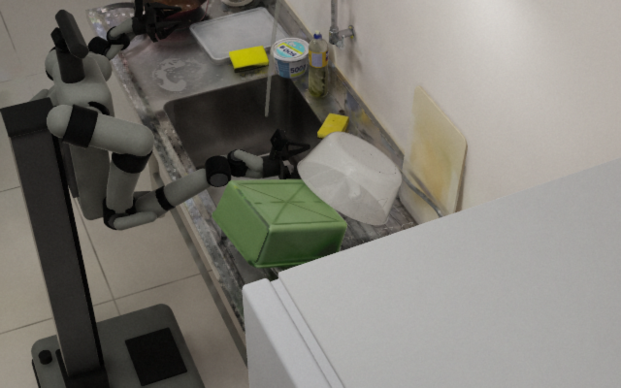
### Planning a pinch grasp on the translucent plastic bowl: how wide is it, in m? Return JSON.
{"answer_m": 0.25}

### Distance of the green plastic tub seen at (245,215) from the lens, in m? Return JSON.
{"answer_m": 2.53}

### farther from camera: the translucent plastic bowl or the yellow sponge seen at (242,64)? Return JSON.
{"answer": "yellow sponge"}

### Give me the range from the camera to the grey metallic tap seen at (334,39). (Unit: m) Return JSON.
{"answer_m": 2.99}

